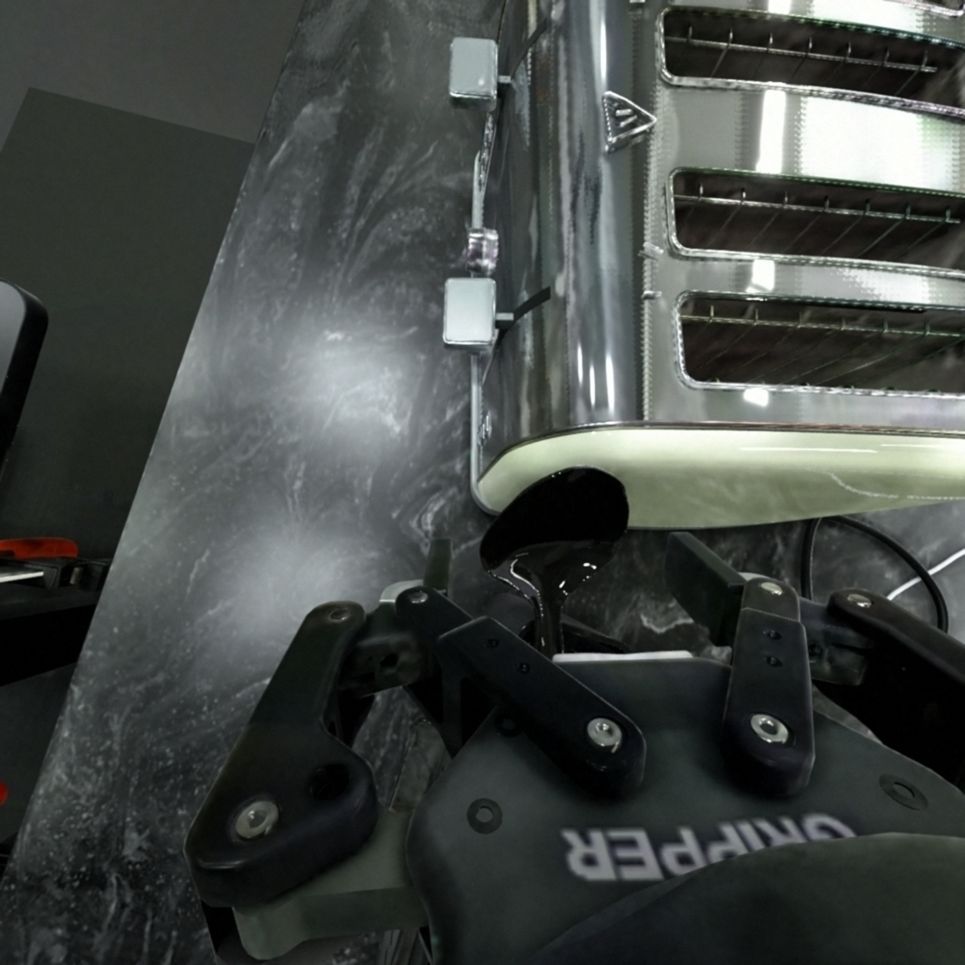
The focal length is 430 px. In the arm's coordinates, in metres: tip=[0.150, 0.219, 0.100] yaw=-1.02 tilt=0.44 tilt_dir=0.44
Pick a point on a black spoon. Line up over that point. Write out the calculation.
Black spoon: pixel (534, 557)
Going straight down, the gripper lands at: (542, 545)
Gap right in the picture ≈ -0.003 m
Gap up in the picture ≈ -0.005 m
Picture right, in the arm's axes = (cos(yaw), sin(yaw)) = (cos(-1.02), sin(-1.02)) = (0.523, -0.852)
Picture up, in the arm's axes = (-sin(yaw), cos(yaw)) = (0.852, 0.523)
Move = gap right × picture right + gap up × picture up = -0.003 × (0.523, -0.852) + (-0.005) × (0.852, 0.523) = (-0.006, 0.000) m
New position = tip + move = (0.150, 0.219) + (-0.006, 0.000) = (0.144, 0.219) m
Length of the move = √((-0.006)² + 0.000²) = 0.006 m
Lined up already (within 0.02 m)? 0.006 < 0.02, so yes
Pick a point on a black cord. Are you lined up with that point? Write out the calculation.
Black cord: pixel (942, 626)
Going straight down, the gripper lands at: (542, 545)
Gap right in the picture ≈ 0.319 m
Gap up in the picture ≈ -0.066 m
Picture right, in the arm's axes = (cos(yaw), sin(yaw)) = (cos(-1.02), sin(-1.02)) = (0.523, -0.852)
Picture up, in the arm's axes = (-sin(yaw), cos(yaw)) = (0.852, 0.523)
Move = gap right × picture right + gap up × picture up = 0.319 × (0.523, -0.852) + (-0.066) × (0.852, 0.523) = (0.111, -0.306) m
New position = tip + move = (0.150, 0.219) + (0.111, -0.306) = (0.261, -0.087) m
Length of the move = √(0.111² + (-0.306)²) = 0.326 m
Lined up (within 0.02 m)? 0.326 ≥ 0.02, so no
